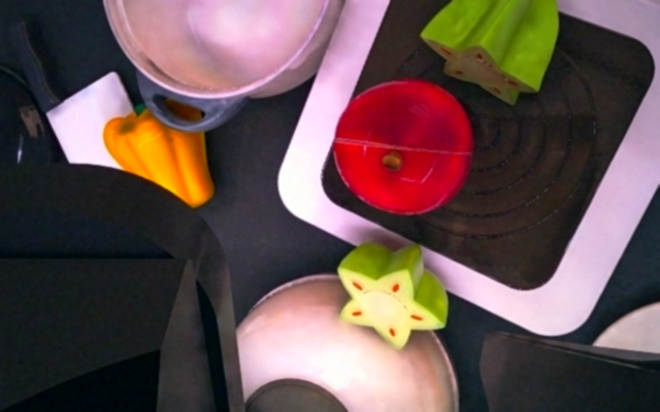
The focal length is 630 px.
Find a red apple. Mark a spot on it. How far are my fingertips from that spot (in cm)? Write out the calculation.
Where the fingertips would meet: at (317, 348), depth ≈ 14.1 cm
Red apple: at (392, 118), depth ≈ 23.0 cm
Forward = object depth - fingertip depth = 23.0 - 14.1 = 8.9 cm
Right of the fingertips ≈ 2.6 cm
Down from the fingertips ≈ -6.4 cm
Straight-line distance = √(forward² + right² + down²) = √(8.9² + 2.6² + (-6.4)²) = 11.3 cm
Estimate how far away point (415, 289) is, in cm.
25.7
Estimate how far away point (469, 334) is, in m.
0.316
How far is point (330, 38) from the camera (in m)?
0.292
